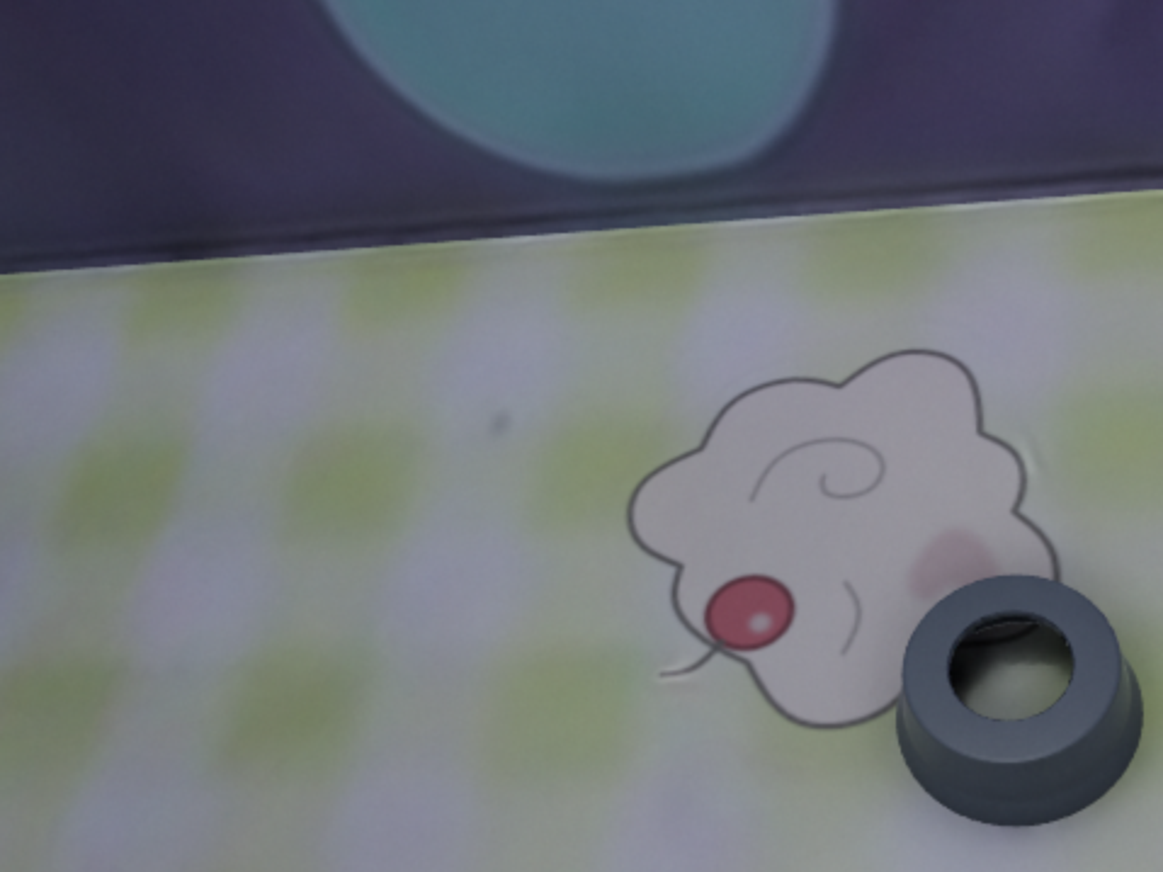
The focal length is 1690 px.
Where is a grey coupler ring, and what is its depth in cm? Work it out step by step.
Position in the image: (999, 785)
Opposite edges: (1019, 576), (1019, 825)
Size in pixels = 825 - 576 = 249 px
Actual size ~ 3.6 cm
Distance = focal length * actual size / size in pixels = 1690 * 3.6 / 249 = 24.4 cm
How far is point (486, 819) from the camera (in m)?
0.259
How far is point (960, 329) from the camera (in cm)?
28.8
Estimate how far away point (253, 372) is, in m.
0.316
